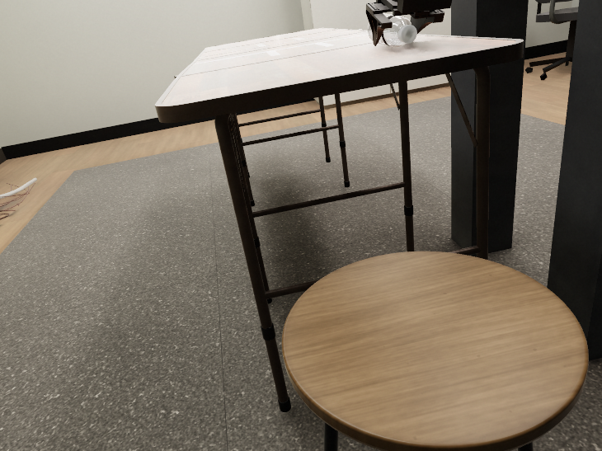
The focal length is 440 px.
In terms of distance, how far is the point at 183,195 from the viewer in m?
2.407

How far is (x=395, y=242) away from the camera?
160.7 cm

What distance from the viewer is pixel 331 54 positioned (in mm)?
975

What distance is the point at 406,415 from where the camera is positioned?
16.40 inches

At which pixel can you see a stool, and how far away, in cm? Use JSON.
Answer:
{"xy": [510, 370], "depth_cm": 44.6}

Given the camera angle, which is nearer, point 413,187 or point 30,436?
point 30,436

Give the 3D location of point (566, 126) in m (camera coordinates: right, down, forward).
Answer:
(0.536, -0.199, 0.899)

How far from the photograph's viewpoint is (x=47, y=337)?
4.582ft

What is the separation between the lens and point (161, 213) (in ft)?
7.297

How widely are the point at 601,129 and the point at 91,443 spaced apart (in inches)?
48.47

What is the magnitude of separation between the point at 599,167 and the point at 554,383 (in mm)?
581

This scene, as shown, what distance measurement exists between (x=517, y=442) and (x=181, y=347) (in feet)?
3.370

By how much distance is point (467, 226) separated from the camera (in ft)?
4.670

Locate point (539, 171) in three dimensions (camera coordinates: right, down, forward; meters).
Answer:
(1.066, -0.243, 1.990)

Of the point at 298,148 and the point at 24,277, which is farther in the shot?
the point at 298,148

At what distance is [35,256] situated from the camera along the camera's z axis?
6.501ft

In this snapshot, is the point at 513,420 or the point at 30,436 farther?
the point at 30,436

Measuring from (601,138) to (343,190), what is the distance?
53.70 inches
